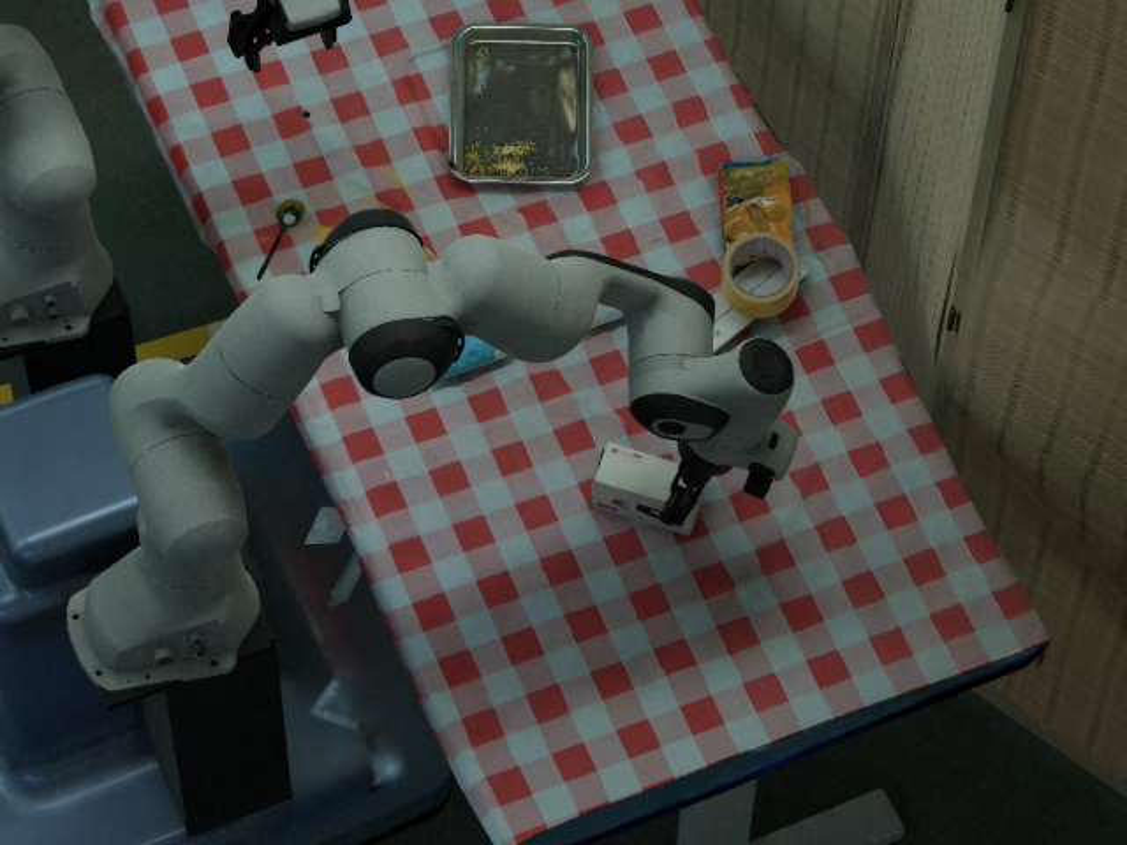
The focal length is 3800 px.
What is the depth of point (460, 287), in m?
3.978
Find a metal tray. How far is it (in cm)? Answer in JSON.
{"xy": [532, 118], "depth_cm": 482.5}
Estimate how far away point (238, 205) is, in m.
4.750
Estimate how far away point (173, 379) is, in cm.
409.8
